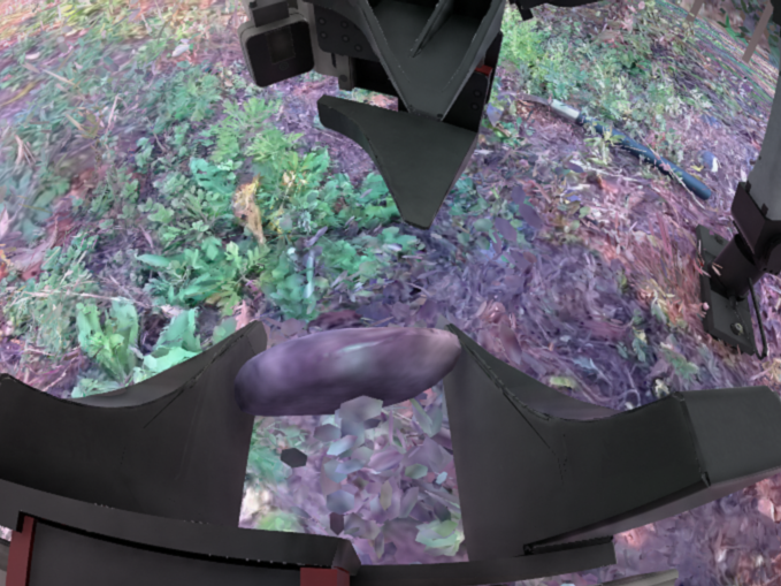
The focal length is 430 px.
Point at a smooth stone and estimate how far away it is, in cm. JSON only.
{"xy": [344, 360], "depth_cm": 9.6}
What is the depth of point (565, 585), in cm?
22.2
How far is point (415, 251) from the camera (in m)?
0.406
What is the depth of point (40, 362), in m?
0.299
